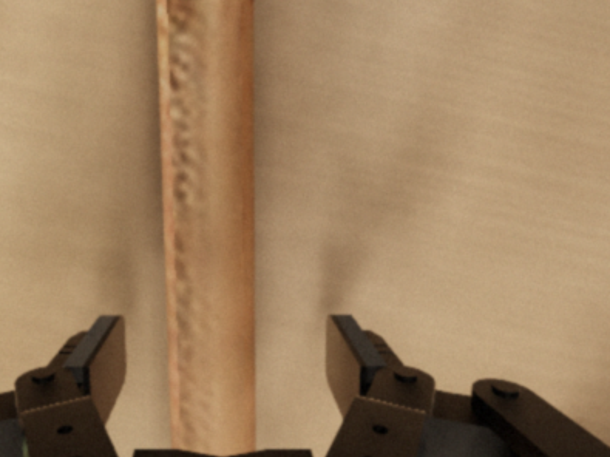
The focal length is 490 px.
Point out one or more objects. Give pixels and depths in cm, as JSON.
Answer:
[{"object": "wooden rolling pin", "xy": [218, 162], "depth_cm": 13.2}]

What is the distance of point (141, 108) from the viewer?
15.1 cm

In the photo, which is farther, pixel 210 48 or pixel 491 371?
pixel 491 371

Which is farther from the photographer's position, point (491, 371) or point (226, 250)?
point (491, 371)

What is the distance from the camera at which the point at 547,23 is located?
0.170 metres

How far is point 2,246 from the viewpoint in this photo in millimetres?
151

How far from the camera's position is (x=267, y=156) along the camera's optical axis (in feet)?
0.531

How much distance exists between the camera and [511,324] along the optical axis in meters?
0.189

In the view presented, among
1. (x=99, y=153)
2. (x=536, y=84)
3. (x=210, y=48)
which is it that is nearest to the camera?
(x=210, y=48)

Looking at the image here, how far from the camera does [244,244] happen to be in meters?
0.142

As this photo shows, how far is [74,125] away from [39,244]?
1.68 inches

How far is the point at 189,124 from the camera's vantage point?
12.9 cm

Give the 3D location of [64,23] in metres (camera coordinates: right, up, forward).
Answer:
(-0.078, 0.066, 0.142)

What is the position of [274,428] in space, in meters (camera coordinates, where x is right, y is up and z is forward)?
(-0.013, -0.073, 0.181)

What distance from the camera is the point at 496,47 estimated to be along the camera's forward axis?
0.169m

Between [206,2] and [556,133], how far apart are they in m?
0.124

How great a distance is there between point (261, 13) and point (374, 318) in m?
0.110

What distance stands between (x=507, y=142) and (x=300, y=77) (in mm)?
73
